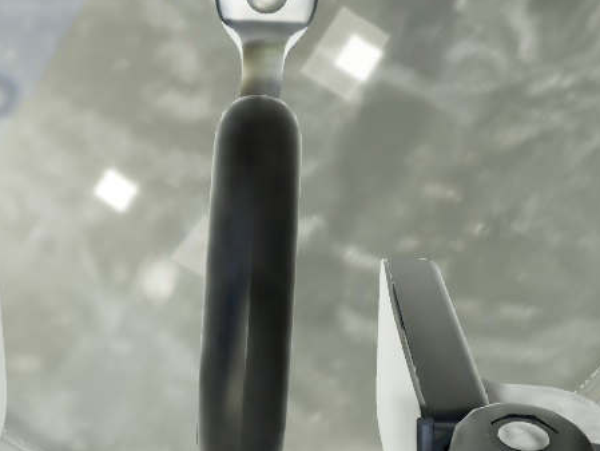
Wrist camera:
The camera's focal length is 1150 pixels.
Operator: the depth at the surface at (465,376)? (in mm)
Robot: 113
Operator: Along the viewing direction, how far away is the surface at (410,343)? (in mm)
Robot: 120
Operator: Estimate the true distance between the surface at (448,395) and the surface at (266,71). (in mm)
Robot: 59
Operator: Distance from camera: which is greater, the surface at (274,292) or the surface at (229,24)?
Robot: surface at (229,24)
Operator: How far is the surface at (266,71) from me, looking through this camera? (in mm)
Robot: 153
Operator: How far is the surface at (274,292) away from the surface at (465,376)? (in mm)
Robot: 32
